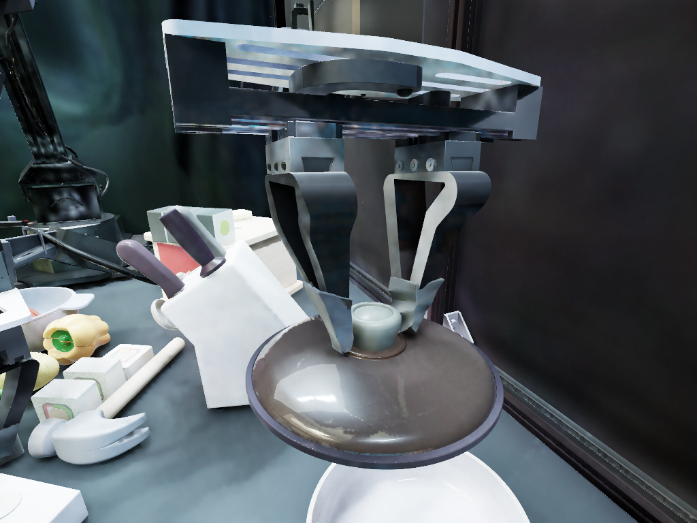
<question>What's the distance to point (693, 430) from the camera position?</question>
<answer>That's 20.2 cm.</answer>
<question>Which one's further back, the pot lid at (446, 397) or the hammer at (101, 437)?</question>
<answer>The hammer is further.</answer>
<question>What is the depth separation between the toy knife at (130, 255) and the pepper at (86, 332), the farther of the two?</question>
<answer>Just about 10.8 cm.</answer>
<question>need distance the pot lid at (446, 397) to the toy utensil at (171, 219)</question>
<answer>Around 21.6 cm.</answer>
